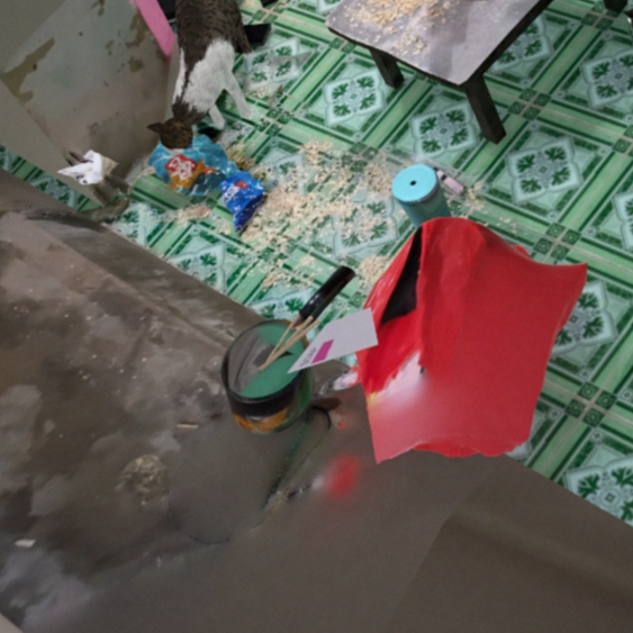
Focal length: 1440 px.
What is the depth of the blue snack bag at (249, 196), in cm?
375.8
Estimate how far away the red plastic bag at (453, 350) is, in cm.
316.3
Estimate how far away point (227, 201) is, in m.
3.738
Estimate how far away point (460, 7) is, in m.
3.471
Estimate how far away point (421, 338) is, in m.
2.991
